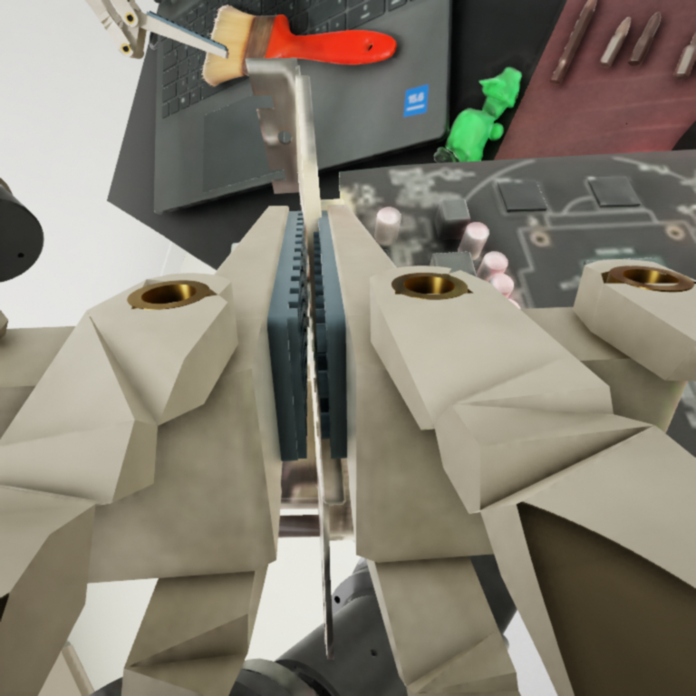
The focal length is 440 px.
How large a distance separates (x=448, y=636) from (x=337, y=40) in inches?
16.00

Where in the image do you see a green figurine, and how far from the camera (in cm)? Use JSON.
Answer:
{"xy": [470, 129], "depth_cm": 29.0}

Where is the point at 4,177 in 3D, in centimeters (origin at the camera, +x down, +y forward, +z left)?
(-47.8, 124.2, 96.2)

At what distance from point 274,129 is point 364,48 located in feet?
0.896

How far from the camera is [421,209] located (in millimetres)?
135

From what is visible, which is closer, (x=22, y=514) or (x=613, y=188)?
(x=22, y=514)

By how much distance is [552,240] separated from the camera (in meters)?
0.132

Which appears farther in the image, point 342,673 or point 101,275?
point 101,275

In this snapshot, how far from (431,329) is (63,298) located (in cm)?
178.1

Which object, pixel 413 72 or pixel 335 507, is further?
pixel 413 72

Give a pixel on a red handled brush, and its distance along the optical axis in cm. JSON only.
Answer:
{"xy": [240, 43], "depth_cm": 40.8}

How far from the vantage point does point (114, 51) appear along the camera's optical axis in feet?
4.234

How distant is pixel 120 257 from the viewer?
1.585 m

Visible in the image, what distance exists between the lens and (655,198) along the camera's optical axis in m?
0.142

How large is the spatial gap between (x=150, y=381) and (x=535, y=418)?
2.0 centimetres

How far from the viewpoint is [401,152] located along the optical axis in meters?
0.344

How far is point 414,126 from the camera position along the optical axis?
320 millimetres

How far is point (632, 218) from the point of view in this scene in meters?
0.138

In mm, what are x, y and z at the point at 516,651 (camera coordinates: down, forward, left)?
(493, 721, -273)
